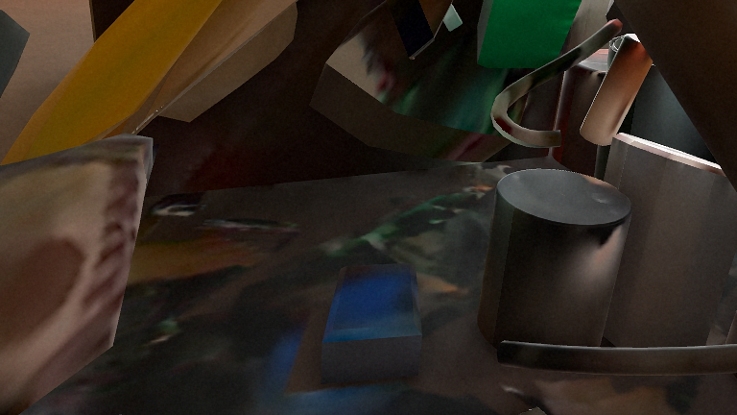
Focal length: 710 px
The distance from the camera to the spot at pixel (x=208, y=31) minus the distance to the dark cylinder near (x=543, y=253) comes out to 65 mm.
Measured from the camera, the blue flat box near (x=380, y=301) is 270 mm away.
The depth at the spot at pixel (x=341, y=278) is 289 mm.
